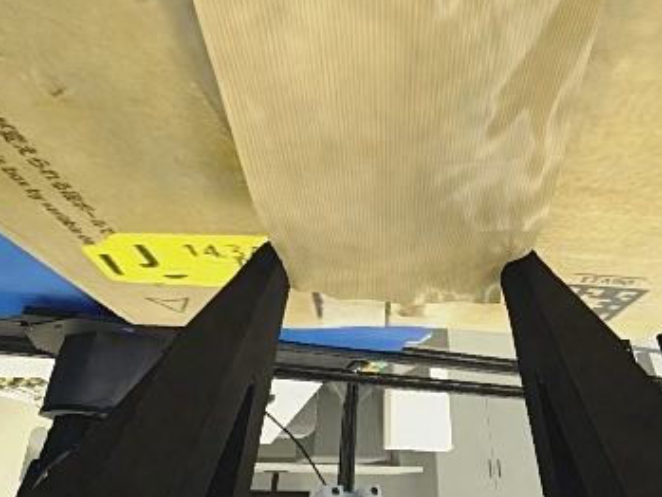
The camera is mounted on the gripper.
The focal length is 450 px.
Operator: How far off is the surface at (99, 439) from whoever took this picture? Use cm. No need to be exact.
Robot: 7
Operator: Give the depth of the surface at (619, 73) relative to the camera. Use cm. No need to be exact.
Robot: 6
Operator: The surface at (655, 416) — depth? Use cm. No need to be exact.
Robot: 6
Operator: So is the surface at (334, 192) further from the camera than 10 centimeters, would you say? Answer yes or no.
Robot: No.
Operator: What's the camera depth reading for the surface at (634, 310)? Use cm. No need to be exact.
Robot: 15
